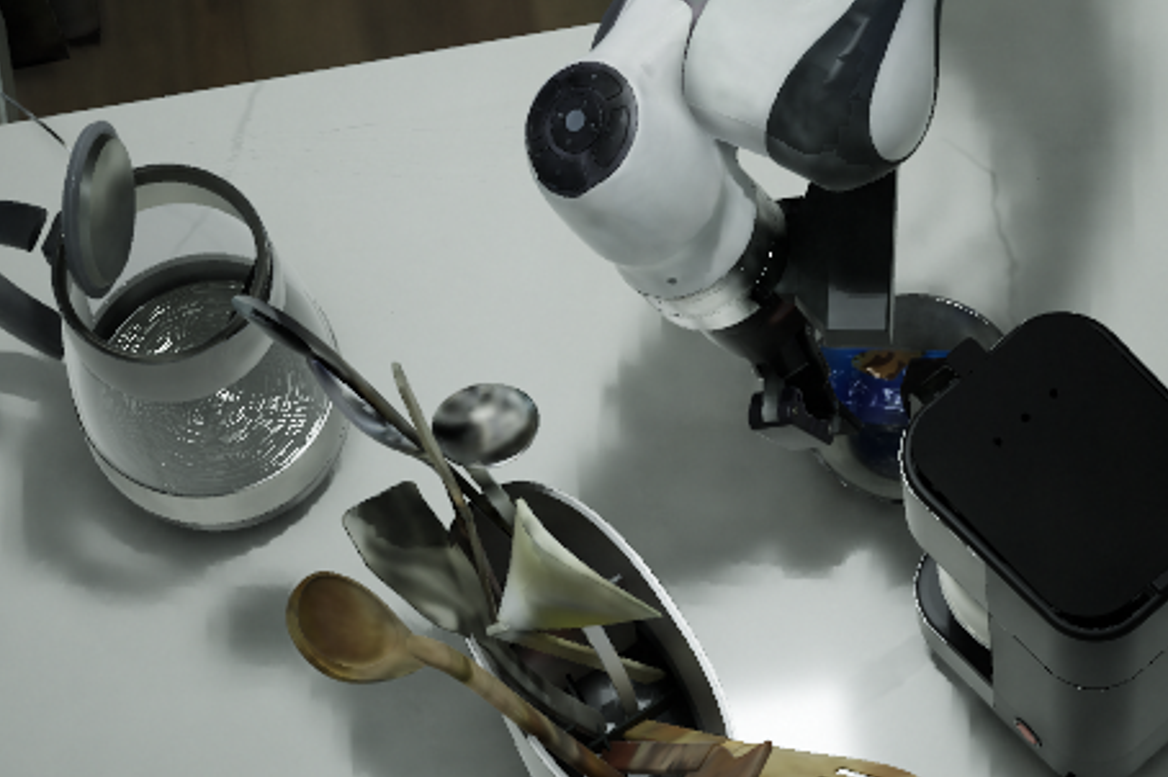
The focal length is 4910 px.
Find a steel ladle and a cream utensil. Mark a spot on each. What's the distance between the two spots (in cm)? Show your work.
Steel ladle: at (487, 410), depth ≈ 269.7 cm
Cream utensil: at (523, 611), depth ≈ 270.0 cm
Gap in the image plane ≈ 11.2 cm
Depth gap = 270.0 - 269.7 = 0.3 cm
Distance = sqrt(gap in the image plane^2 + depth gap^2) = sqrt(11.2^2 + 0.3^2) = 11.2 cm
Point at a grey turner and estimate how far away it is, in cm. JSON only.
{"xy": [405, 531], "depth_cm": 270.5}
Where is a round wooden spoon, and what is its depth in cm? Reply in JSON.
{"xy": [330, 616], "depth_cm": 258.6}
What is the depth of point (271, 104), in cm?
298.0
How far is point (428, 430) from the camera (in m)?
2.65
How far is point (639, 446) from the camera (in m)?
2.89
